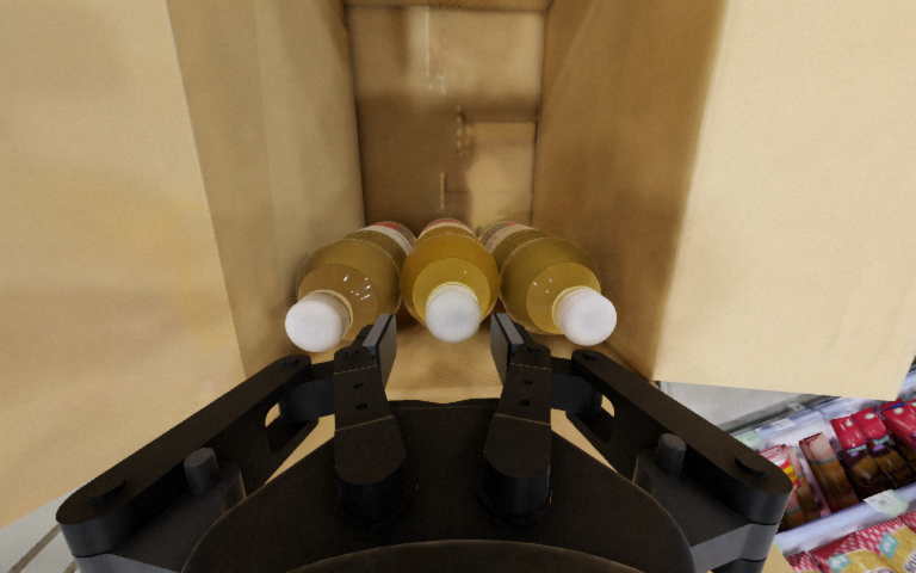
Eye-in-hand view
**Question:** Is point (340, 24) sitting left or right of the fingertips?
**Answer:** Left

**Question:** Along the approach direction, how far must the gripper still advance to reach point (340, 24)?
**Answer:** About 254 millimeters

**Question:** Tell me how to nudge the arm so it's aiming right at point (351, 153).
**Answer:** 105 millimeters left, 117 millimeters up

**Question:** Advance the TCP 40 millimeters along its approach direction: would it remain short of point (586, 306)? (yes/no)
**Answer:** No

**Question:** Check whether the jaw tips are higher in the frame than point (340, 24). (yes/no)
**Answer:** No

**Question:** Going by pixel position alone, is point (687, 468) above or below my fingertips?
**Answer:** Below

